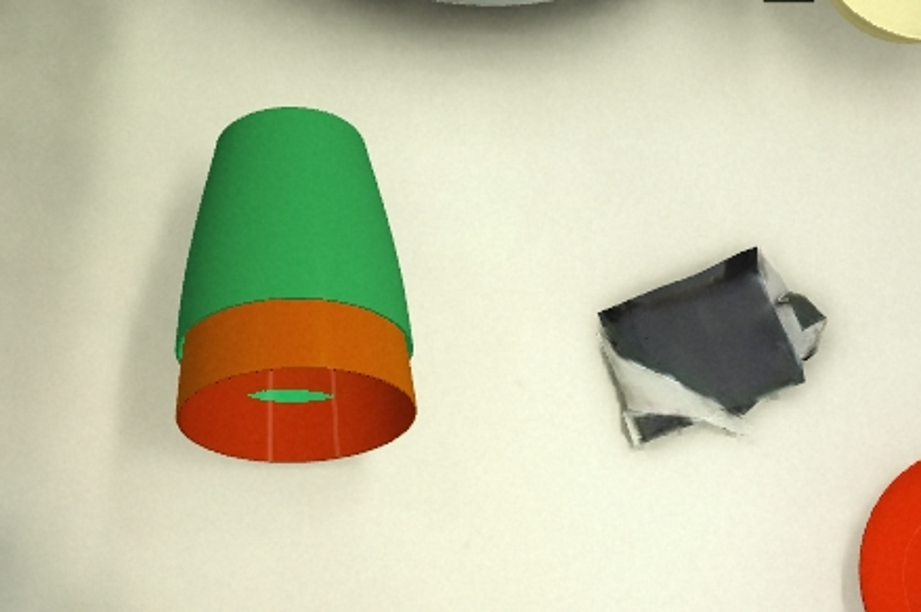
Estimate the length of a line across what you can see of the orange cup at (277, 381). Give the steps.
True size ≈ 7.4 cm
Endpoints: (178, 381), (413, 381)
Size in the image = 413 - 178 = 235 px
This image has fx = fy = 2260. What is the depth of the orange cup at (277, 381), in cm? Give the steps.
Distance from the camera = focal length × true size / size in the image = 2260 × 7.4 / 235 = 71.2 cm
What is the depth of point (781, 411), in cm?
79.8
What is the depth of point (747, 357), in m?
0.80
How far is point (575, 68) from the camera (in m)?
0.83
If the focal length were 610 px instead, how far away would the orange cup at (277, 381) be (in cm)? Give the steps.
Distance from the camera = focal length × true size / size in the image = 610 × 7.4 / 235 = 19.2 cm
